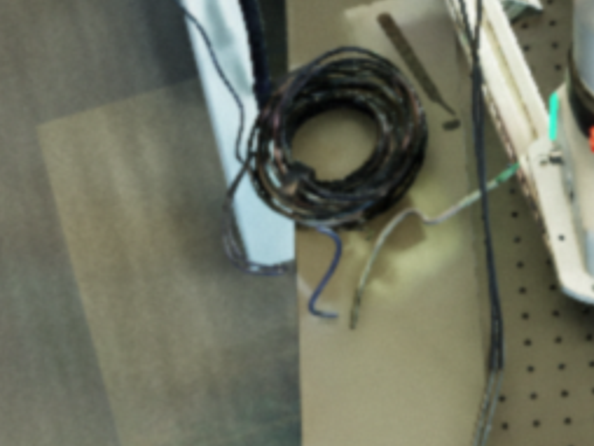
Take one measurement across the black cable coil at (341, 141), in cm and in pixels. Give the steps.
Physical size ≈ 16.9 cm
Edges: (273, 210), (406, 77)
Apparent size = √((406 − 273)² + (210 − 77)²) = 188 px
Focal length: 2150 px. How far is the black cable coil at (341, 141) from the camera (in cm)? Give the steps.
Depth = focal length × physical size / apparent size = 2150 × 16.9 / 188 = 193.3 cm
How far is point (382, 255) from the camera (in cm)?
188.5
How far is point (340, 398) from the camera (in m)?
1.822
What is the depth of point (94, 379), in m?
2.713
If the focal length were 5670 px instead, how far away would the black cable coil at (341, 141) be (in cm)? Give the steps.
Depth = focal length × physical size / apparent size = 5670 × 16.9 / 188 = 509.7 cm
